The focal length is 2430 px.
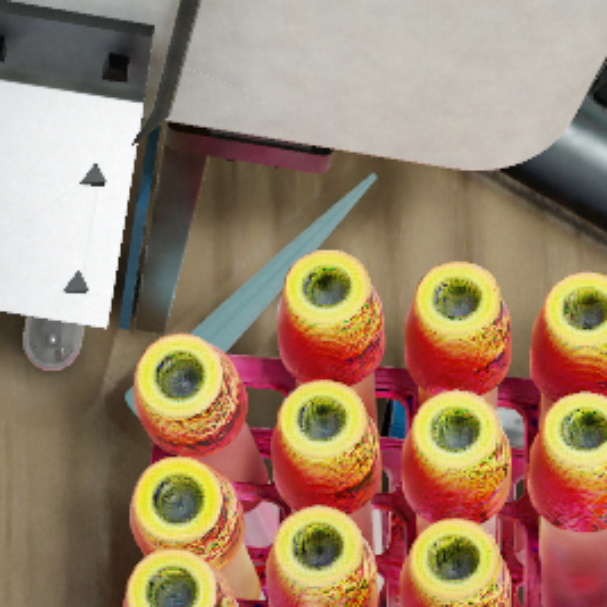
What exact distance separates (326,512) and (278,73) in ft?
0.210

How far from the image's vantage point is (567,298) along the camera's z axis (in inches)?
14.65

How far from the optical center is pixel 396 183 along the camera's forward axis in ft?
1.637

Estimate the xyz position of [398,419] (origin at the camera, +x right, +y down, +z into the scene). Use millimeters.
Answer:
(18, 22, 460)

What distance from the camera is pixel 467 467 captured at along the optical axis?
357mm

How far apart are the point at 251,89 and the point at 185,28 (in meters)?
0.031

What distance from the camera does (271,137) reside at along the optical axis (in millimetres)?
373

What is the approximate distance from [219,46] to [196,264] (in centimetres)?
14.0

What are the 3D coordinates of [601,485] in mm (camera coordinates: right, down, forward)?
(44, 27, 364)

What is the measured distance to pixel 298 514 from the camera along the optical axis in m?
0.352

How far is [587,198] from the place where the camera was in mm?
491

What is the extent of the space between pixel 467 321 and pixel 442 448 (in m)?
0.021

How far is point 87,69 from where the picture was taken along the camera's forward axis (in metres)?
0.353

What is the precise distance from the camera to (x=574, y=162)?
0.487m
